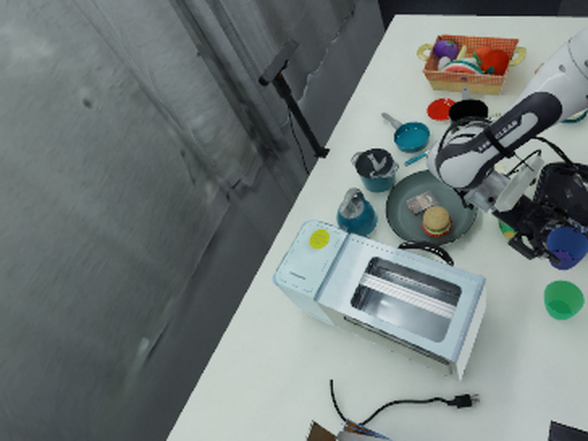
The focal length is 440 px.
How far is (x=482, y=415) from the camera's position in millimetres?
938

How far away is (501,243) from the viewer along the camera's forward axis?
1104mm

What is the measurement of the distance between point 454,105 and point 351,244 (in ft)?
1.957

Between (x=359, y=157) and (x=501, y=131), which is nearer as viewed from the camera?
(x=501, y=131)

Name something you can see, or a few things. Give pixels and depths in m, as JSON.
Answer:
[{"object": "light blue appliance", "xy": [340, 259], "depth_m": 1.016}, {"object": "teal frying pan", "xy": [409, 136], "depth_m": 1.379}, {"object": "blue cup", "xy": [564, 241], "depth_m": 0.921}, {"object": "checkered basket", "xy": [443, 83], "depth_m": 1.385}]

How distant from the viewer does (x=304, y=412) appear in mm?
1076

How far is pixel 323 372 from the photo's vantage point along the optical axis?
1.106 metres

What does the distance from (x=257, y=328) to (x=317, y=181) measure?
1.617 ft

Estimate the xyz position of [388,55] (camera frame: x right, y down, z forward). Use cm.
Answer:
(36.7, -63.2, 161.3)

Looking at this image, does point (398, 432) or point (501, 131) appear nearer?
point (501, 131)

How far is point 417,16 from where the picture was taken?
167.2cm

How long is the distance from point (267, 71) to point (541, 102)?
0.684m

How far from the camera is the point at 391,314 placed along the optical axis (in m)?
1.005

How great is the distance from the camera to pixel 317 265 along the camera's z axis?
1020 mm

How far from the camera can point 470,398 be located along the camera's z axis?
37.88 inches

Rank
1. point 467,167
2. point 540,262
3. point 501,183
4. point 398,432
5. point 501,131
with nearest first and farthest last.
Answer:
point 501,131
point 467,167
point 501,183
point 398,432
point 540,262

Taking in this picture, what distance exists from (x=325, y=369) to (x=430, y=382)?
25.3 cm

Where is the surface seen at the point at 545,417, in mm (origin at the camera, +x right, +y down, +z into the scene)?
(519, 401, 896)
